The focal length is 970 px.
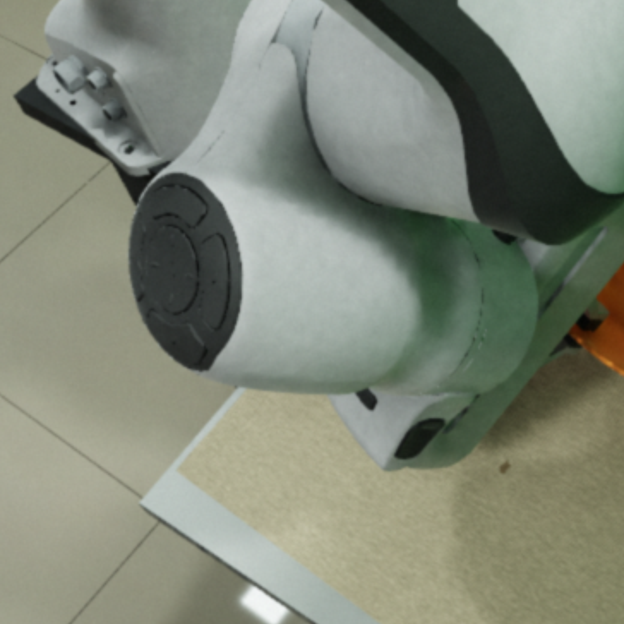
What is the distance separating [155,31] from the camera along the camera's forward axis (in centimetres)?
68.4

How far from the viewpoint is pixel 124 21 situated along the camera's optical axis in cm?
68.3

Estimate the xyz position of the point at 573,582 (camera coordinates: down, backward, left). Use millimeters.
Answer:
(156, -536, -150)

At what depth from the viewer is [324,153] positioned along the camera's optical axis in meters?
0.37

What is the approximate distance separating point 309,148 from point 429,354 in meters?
0.10

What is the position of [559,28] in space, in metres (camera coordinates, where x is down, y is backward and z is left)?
(-0.086, -0.288, -0.075)

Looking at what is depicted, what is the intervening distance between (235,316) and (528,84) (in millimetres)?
126

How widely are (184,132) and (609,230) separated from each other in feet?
1.25

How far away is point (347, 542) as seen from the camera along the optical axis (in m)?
0.58

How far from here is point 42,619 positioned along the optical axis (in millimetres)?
1409

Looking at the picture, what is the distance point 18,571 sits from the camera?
1460mm

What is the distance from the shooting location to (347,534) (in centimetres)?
58.3

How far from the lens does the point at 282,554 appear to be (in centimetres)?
58.6

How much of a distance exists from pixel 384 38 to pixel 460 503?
36.5cm

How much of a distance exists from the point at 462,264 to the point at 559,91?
130 mm

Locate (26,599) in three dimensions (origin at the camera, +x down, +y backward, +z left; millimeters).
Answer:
(411, -1432, 401)

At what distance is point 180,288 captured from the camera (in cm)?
35.5

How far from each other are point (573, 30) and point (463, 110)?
4.1 cm
